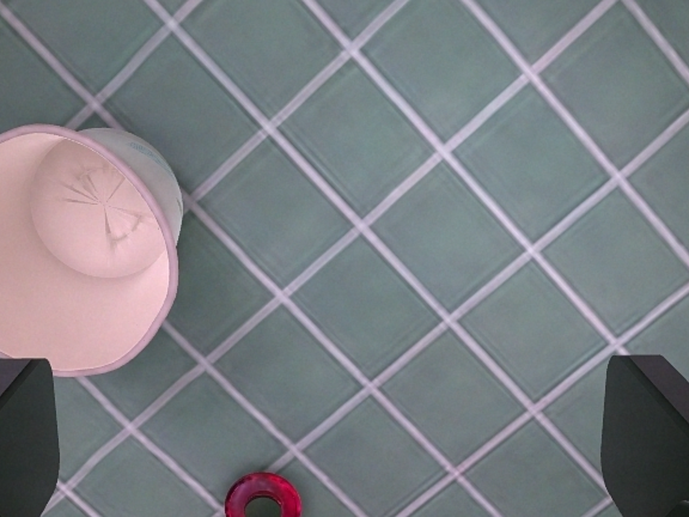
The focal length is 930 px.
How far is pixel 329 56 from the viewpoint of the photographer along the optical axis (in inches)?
12.45

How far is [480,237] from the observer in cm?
33.3

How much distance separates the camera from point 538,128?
0.323 m

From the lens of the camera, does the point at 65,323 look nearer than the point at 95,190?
Yes

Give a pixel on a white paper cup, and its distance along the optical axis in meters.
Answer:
(41,241), 0.323 meters

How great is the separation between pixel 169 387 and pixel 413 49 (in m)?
0.151

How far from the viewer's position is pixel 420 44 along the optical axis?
31.5 centimetres

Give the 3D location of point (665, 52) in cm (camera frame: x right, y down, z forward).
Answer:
(10.8, -7.0, 31.7)

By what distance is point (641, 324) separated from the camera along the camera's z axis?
1.123 ft

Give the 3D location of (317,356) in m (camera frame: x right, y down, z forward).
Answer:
(-0.010, 0.036, 0.344)

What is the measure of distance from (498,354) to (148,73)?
6.33 inches

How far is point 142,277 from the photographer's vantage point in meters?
0.311

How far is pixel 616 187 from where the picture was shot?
1.079 feet

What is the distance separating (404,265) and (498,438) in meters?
0.077

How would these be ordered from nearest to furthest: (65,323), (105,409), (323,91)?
(65,323) → (323,91) → (105,409)

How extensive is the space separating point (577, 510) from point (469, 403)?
6.1 cm

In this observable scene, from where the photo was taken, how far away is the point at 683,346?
1.131 ft

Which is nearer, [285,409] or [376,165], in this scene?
[376,165]
